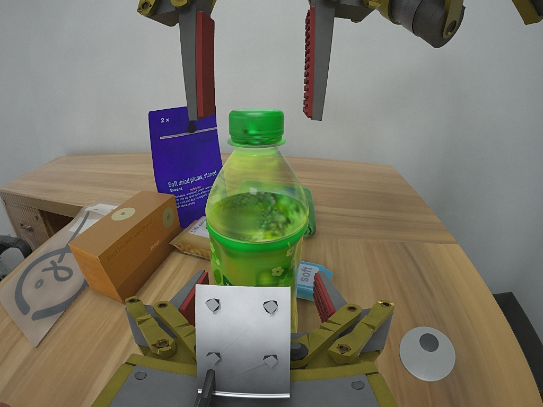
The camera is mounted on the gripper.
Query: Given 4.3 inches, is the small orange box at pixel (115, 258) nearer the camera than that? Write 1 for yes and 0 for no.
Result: 0
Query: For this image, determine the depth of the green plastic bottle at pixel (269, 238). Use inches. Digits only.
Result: 4.8
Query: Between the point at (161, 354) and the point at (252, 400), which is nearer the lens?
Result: point at (252, 400)
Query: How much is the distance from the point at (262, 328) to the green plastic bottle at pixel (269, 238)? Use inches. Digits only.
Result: 2.5
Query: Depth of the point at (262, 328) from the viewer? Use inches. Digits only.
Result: 2.4
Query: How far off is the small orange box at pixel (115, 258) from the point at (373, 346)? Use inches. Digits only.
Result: 9.5
